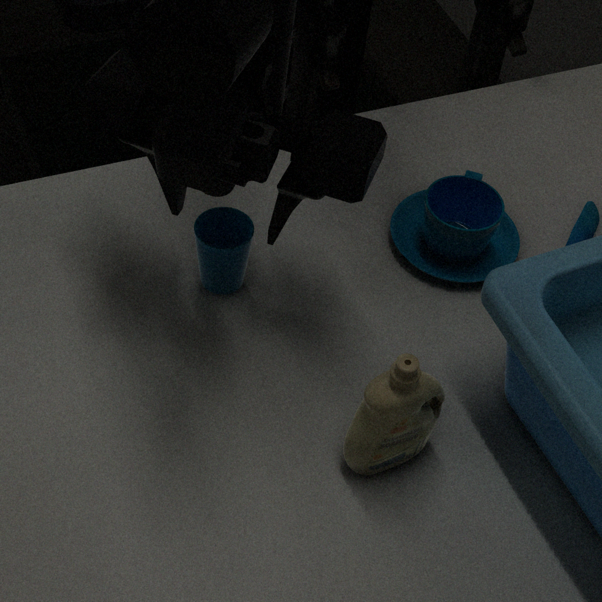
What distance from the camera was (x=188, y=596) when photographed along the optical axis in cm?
61.0

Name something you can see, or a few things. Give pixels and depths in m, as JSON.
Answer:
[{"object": "cream bottle", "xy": [373, 444], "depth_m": 0.643}, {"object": "blue cup", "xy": [226, 276], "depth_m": 0.742}, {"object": "blue mug", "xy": [472, 217], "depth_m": 0.813}]

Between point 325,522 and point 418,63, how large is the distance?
1.542m

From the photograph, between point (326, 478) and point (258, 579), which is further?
point (326, 478)

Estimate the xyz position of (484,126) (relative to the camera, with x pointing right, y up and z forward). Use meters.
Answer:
(0.156, 0.148, 0.910)

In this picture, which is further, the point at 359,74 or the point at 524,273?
the point at 359,74

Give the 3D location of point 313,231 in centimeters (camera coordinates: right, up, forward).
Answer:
(1.0, 5.3, 81.0)

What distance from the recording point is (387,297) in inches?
30.41

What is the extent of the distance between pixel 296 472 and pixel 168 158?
0.213 m

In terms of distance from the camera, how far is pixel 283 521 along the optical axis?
64.6 centimetres

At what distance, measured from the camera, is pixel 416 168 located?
2.845ft

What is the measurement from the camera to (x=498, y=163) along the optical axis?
0.880 metres

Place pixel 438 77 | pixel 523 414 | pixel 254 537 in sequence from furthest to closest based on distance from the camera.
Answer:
pixel 438 77
pixel 523 414
pixel 254 537

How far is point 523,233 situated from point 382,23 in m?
1.399

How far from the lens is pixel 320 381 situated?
0.718 meters

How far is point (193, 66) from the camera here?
53.4cm

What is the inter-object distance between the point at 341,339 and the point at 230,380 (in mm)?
85

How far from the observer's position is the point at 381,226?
82.0 centimetres
